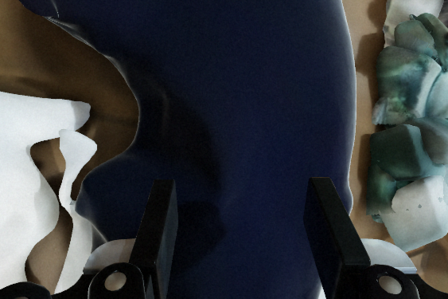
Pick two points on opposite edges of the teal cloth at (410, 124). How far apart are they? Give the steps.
Actual size: about 17.5 cm
Edge pixels: (395, 27), (429, 243)
Apparent size = sqrt((429 - 395)^2 + (243 - 27)^2) = 219 px
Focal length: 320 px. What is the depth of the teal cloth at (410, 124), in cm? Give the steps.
Distance from the camera = focal length * actual size / apparent size = 320 * 17.5 / 219 = 25.6 cm
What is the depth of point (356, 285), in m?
0.077
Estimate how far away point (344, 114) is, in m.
0.182
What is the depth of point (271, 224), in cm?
15.7
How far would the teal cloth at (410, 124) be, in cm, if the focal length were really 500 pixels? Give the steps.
Distance from the camera = focal length * actual size / apparent size = 500 * 17.5 / 219 = 40.0 cm
